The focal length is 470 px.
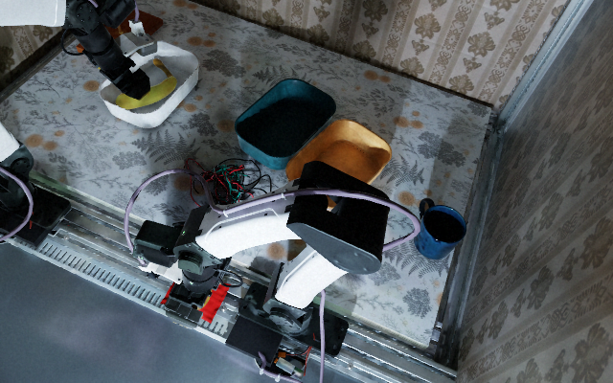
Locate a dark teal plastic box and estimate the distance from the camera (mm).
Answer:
(279, 128), 1160 mm

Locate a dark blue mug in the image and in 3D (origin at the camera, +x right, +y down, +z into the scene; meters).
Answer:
(430,242), at (0.249, 0.103, 0.950)

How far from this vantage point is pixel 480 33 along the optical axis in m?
1.159

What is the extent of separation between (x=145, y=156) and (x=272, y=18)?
0.578 meters

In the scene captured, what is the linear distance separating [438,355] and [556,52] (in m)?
0.727

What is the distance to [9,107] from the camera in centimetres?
112.1

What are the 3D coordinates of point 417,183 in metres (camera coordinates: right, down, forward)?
(0.260, -0.019, 1.112)

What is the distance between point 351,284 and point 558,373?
1.539 feet

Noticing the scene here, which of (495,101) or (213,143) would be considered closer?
(213,143)

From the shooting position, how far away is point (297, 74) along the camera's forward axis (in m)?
1.282

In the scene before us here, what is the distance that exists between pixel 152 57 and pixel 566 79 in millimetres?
970

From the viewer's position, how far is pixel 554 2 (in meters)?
1.037

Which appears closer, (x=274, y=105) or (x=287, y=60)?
(x=274, y=105)

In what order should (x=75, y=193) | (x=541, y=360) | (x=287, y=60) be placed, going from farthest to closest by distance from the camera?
(x=287, y=60), (x=75, y=193), (x=541, y=360)

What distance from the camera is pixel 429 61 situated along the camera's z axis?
50.12 inches

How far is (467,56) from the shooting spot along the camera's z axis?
3.991ft

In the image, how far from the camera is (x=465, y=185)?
44.19 inches

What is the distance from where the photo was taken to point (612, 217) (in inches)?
21.35

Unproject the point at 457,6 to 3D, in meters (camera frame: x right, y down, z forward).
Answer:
(0.361, -0.443, 1.130)
